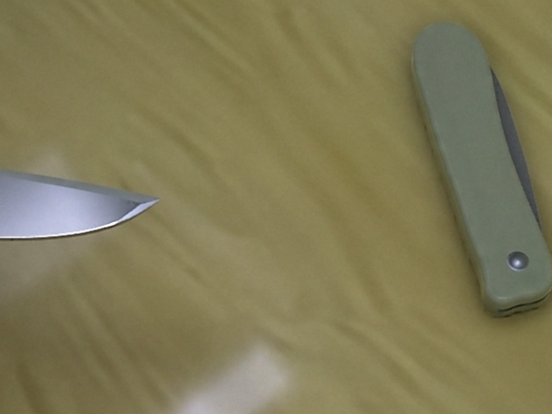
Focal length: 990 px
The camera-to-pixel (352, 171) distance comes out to 30.3 cm.
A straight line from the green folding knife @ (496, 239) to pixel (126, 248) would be 10.8 cm long.
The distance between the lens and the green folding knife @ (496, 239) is 27.5 cm.
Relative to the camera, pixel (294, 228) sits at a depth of 29.4 cm.
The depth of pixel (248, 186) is 30.2 cm.
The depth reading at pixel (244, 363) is 27.3 cm.
